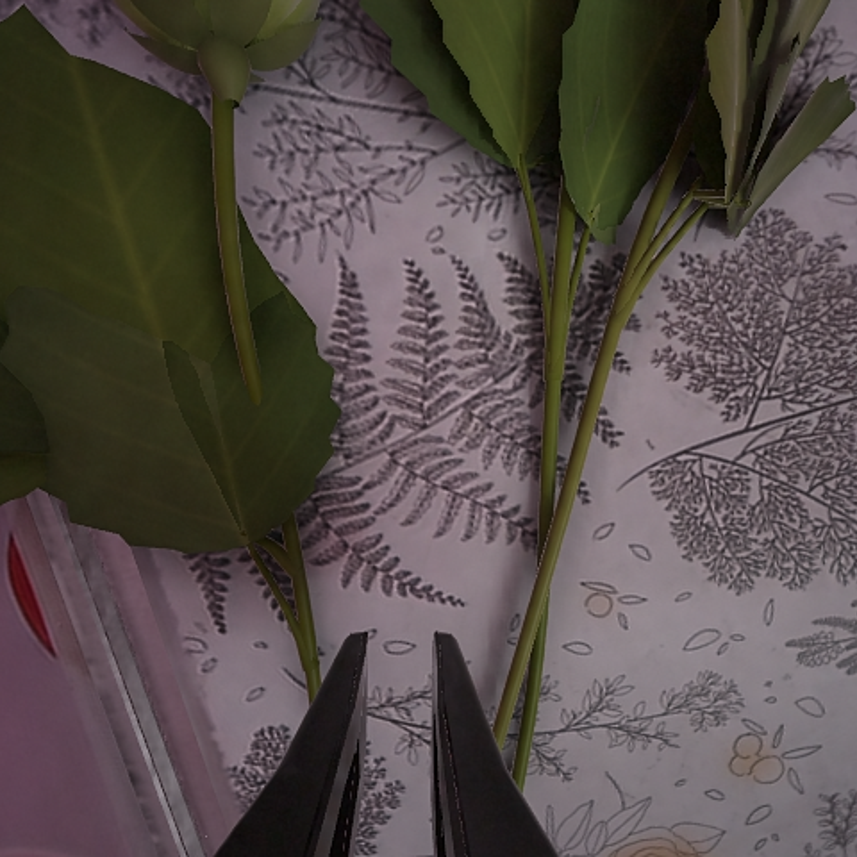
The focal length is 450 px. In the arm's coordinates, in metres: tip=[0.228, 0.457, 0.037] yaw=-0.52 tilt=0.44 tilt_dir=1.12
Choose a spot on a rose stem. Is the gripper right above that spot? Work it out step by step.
Rose stem: pixel (738, 116)
Where the gripper would land: (408, 594)
Gap right in the picture ~ 0.072 m
Gap up in the picture ~ 0.120 m
Picture right, in the arm's axes = (cos(yaw), sin(yaw)) = (cos(-0.52), sin(-0.52)) = (0.868, -0.497)
Picture up, in the arm's axes = (-sin(yaw), cos(yaw)) = (0.497, 0.868)
Move = gap right * picture right + gap up * picture up = 0.072 * (0.868, -0.497) + 0.120 * (0.497, 0.868) = (0.122, 0.068) m
Goal = tip + move = (0.228, 0.457) + (0.122, 0.068) = (0.350, 0.525) m
Length of the move = sqrt(0.122**2 + 0.068**2) = 0.140 m
Lined up (within 0.02 m)? 0.140 >= 0.02, so no
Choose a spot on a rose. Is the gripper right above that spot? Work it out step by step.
Rose: pixel (6, 349)
Where the gripper would land: (408, 594)
Gap right in the picture ~ -0.091 m
Gap up in the picture ~ 0.065 m
Picture right, in the arm's axes = (cos(yaw), sin(yaw)) = (cos(-0.52), sin(-0.52)) = (0.868, -0.497)
Picture up, in the arm's axes = (-sin(yaw), cos(yaw)) = (0.497, 0.868)
Move = gap right * picture right + gap up * picture up = -0.091 * (0.868, -0.497) + 0.065 * (0.497, 0.868) = (-0.047, 0.102) m
Goal = tip + move = (0.228, 0.457) + (-0.047, 0.102) = (0.181, 0.559) m
Length of the move = sqrt((-0.047)**2 + 0.102**2) = 0.112 m
Lined up (within 0.02 m)? 0.112 >= 0.02, so no
